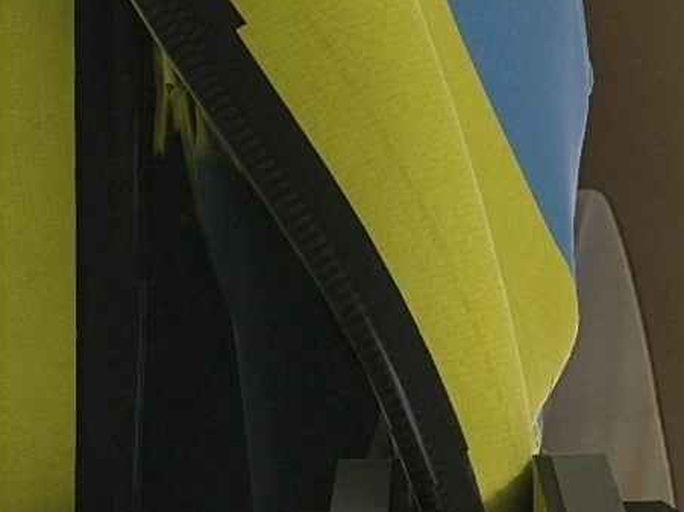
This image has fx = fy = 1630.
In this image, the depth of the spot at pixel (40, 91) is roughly 0.144 metres.
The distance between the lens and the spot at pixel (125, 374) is 0.148 metres.
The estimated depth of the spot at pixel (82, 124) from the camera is 0.144 metres.
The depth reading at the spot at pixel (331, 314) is 0.186 metres.
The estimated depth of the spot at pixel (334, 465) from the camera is 0.190 metres.
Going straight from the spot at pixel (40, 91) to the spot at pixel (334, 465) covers 0.065 metres.
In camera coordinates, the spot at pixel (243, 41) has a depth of 0.138 metres.
